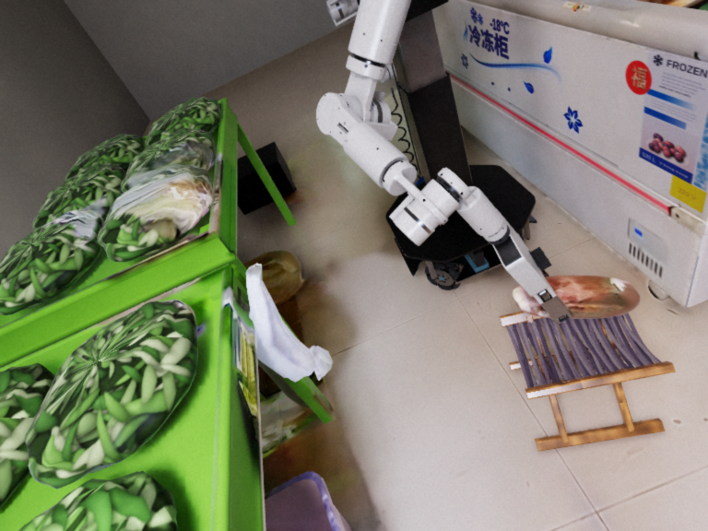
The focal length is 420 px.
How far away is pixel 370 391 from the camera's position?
1494 mm

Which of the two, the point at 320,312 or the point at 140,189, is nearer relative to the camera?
the point at 140,189

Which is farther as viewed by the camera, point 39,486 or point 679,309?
point 679,309

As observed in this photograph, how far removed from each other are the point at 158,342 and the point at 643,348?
109.0 cm

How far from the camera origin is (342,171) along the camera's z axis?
2.735 m

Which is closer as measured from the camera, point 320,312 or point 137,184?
point 137,184

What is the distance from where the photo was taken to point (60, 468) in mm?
692

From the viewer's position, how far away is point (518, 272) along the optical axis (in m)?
0.772

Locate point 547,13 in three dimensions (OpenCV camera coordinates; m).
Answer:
(0.556, -0.726, 1.202)

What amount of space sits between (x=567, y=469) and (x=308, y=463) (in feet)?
2.554

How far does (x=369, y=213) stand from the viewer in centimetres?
228.2

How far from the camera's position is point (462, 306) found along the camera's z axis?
1.612 metres

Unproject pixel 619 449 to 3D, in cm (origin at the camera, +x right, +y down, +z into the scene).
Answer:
(69.8, 48.5, 110.0)

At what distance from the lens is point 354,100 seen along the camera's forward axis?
866 mm

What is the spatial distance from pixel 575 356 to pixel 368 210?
4.727 ft

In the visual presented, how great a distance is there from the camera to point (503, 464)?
117.3cm

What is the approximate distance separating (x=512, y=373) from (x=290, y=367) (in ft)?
2.393
